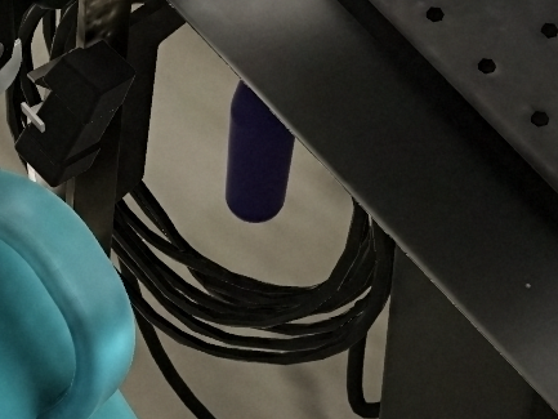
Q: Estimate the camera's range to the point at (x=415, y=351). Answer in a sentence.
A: That's 1119 mm.
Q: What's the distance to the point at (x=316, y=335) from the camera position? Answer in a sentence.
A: I'd estimate 1167 mm.
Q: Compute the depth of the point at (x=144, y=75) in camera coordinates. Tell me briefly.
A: About 1100 mm.
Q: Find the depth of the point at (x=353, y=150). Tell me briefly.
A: 988 mm.
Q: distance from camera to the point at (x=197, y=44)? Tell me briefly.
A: Around 2004 mm.
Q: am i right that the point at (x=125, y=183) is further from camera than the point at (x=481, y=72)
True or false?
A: true
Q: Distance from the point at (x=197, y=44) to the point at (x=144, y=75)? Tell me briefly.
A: Somewhere around 906 mm.
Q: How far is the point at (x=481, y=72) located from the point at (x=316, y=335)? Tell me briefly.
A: Around 203 mm.
